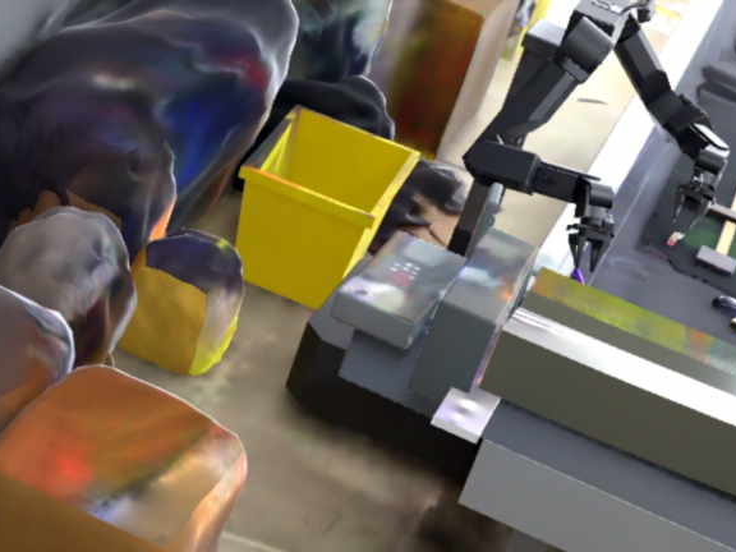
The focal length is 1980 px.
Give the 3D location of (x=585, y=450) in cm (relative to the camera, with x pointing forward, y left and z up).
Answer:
(401.5, -44.1, -35.3)

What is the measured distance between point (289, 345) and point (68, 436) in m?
1.599

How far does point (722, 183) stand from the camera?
5578mm

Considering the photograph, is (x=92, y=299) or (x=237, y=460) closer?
(x=237, y=460)

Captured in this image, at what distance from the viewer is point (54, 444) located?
4074 millimetres

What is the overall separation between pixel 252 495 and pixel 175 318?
57.1 centimetres

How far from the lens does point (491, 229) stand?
4377mm

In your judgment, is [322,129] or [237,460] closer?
[237,460]

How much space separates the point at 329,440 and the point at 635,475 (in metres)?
1.433

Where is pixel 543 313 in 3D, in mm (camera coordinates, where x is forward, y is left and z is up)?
(4261, -378, -81)

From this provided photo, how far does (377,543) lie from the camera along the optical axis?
491.6 cm

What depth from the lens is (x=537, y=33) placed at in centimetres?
500.8

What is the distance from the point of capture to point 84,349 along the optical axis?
4682 millimetres

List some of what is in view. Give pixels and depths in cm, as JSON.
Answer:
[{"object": "yellow crate", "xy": [341, 171], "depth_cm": 623.3}, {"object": "long grey beam", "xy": [691, 395], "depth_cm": 404.0}, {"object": "yellow bag", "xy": [188, 270], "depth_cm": 523.4}, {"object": "grey control panel", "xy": [401, 293], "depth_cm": 429.3}]

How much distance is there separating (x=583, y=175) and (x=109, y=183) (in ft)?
4.258

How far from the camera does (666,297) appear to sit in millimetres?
4797

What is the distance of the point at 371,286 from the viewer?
427.8 centimetres

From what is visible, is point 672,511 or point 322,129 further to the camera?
point 322,129
